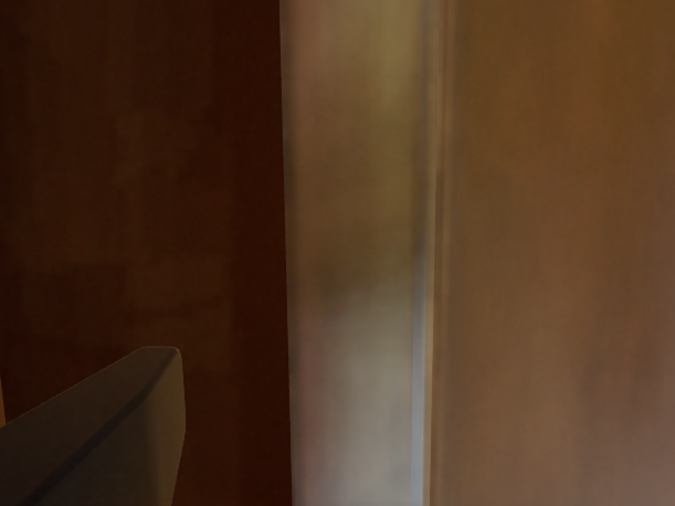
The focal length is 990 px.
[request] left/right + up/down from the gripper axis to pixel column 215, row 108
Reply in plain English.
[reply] Shift 6.3 cm to the left and 2.3 cm down.
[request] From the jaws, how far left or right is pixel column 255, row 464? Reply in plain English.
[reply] I'd say 5.3 cm to the left.
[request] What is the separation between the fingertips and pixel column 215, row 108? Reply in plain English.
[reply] The gap is 22.7 cm.
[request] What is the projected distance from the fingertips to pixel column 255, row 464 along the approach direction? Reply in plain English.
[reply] About 21.2 cm, forward only.
